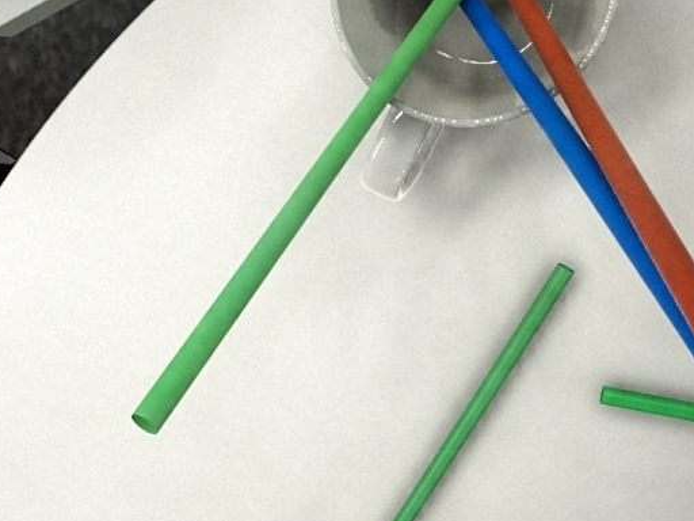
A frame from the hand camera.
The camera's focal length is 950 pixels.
the point at (29,42) minus the green stick at (259,266) depth: 0.971 m.
viewer distance to the point at (129,445): 0.474 m.
the point at (335,310) vs the point at (651,228) depth delta: 0.201 m.
measured depth of the point at (365,406): 0.443 m.
camera range to the point at (133,286): 0.457 m.
the point at (452,232) observed depth: 0.420 m.
